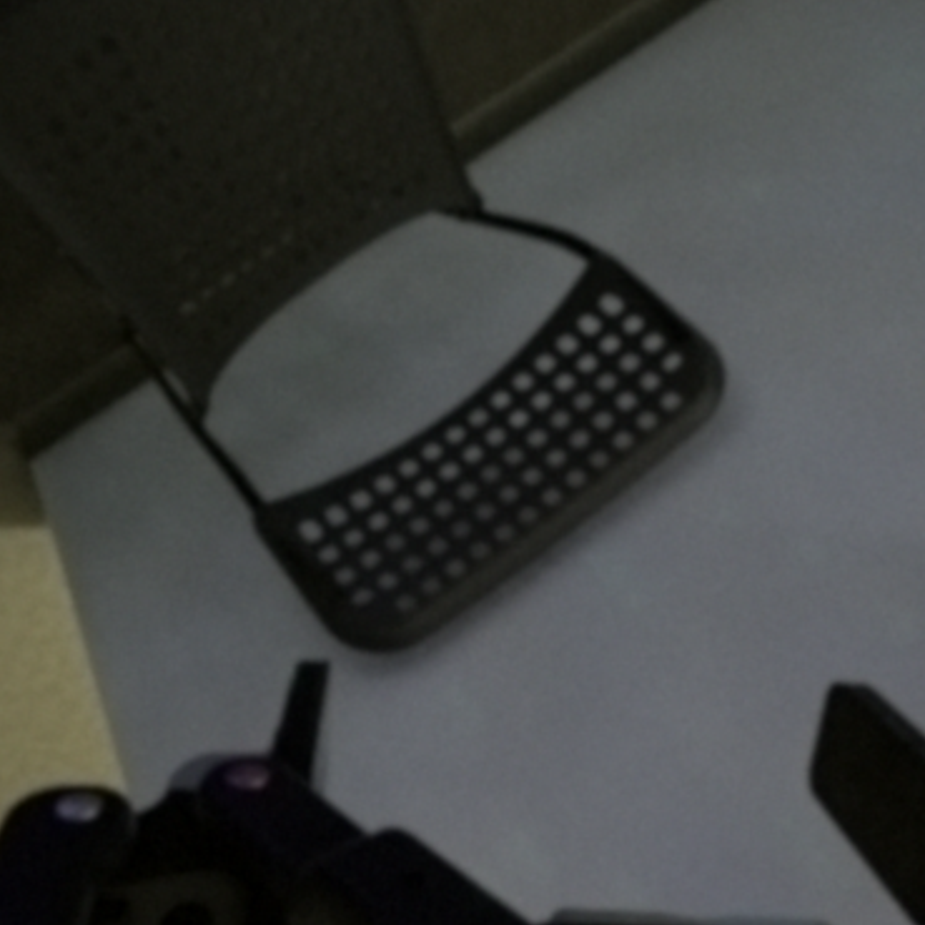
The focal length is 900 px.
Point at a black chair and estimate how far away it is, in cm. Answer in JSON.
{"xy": [63, 11], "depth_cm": 64.4}
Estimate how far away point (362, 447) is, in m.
0.890
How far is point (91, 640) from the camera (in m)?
0.865
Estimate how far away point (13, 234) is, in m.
1.099
